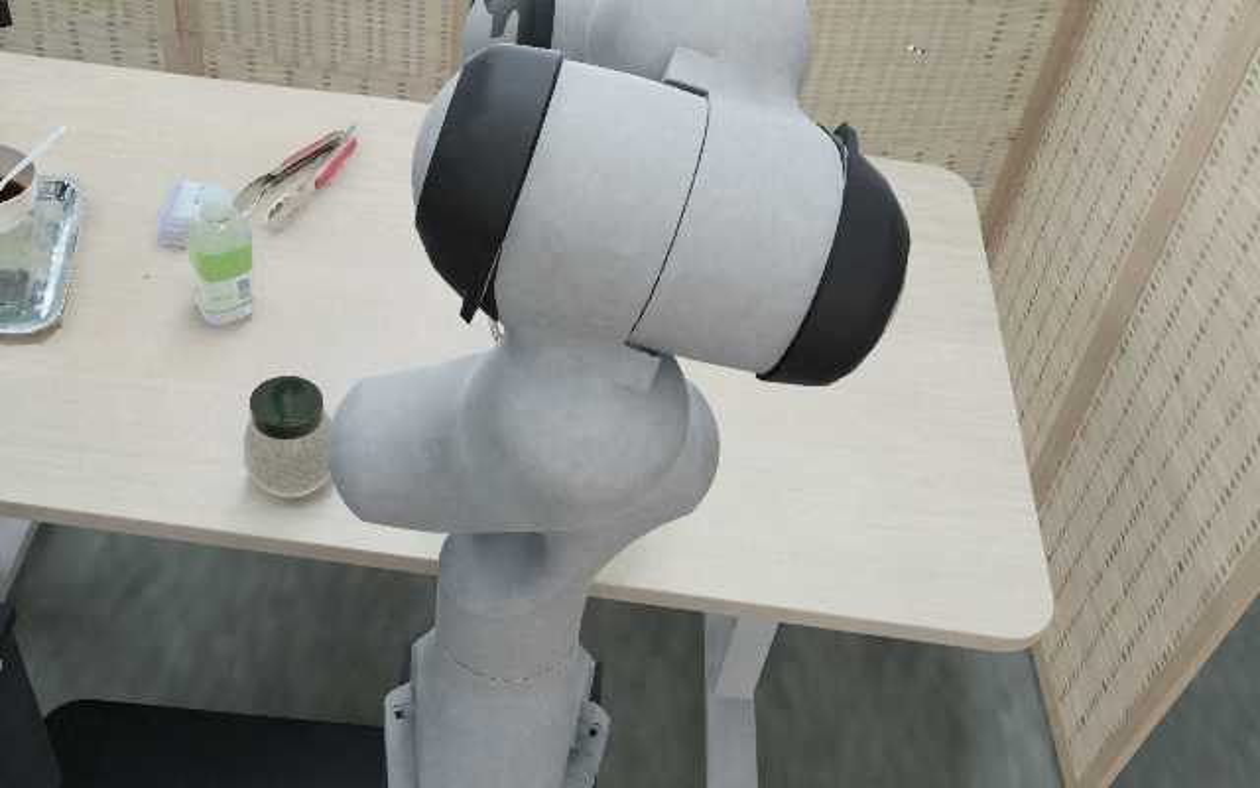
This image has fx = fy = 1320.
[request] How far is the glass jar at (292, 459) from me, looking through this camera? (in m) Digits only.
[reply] 1.20
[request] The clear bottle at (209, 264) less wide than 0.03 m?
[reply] no
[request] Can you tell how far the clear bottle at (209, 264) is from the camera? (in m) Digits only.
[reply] 1.33
